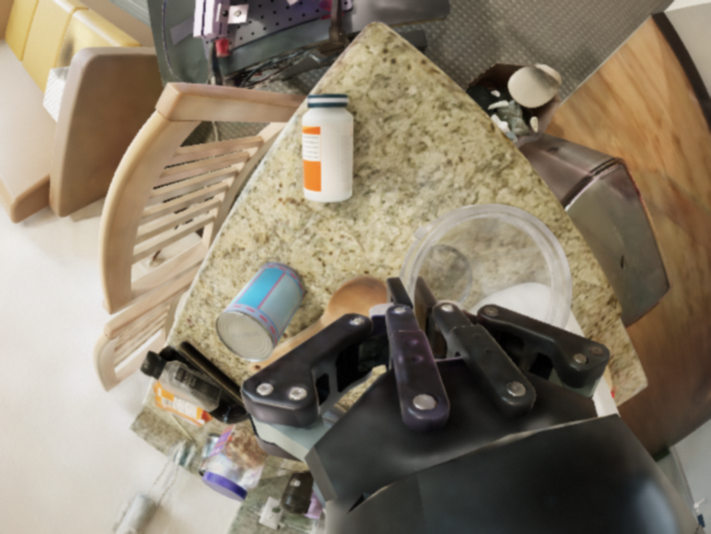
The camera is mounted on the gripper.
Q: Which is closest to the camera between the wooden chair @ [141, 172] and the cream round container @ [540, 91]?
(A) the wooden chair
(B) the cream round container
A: A
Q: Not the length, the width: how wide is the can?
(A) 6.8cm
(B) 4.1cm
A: A
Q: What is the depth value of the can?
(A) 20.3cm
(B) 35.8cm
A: B
